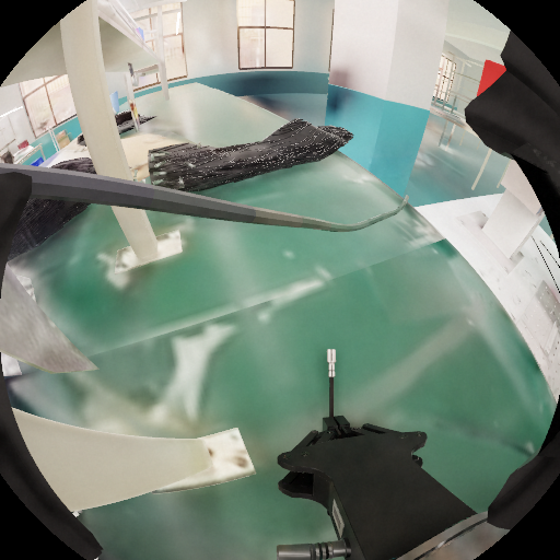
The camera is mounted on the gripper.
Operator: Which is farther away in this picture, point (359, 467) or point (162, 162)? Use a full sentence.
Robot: Between point (359, 467) and point (162, 162), the one lying at greater depth is point (162, 162).
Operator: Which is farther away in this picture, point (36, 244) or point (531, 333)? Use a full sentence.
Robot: Between point (36, 244) and point (531, 333), the one lying at greater depth is point (36, 244).
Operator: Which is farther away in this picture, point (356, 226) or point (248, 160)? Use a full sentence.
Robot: Between point (356, 226) and point (248, 160), the one lying at greater depth is point (248, 160).
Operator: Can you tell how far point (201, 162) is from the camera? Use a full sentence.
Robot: Point (201, 162) has a depth from the camera of 38.8 centimeters.
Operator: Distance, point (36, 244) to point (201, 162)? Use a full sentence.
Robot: Measured in 3D, the distance from point (36, 244) to point (201, 162) is 43.6 centimeters.
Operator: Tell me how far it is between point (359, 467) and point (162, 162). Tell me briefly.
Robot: Straight-line distance, point (359, 467) to point (162, 162): 48.9 centimeters.
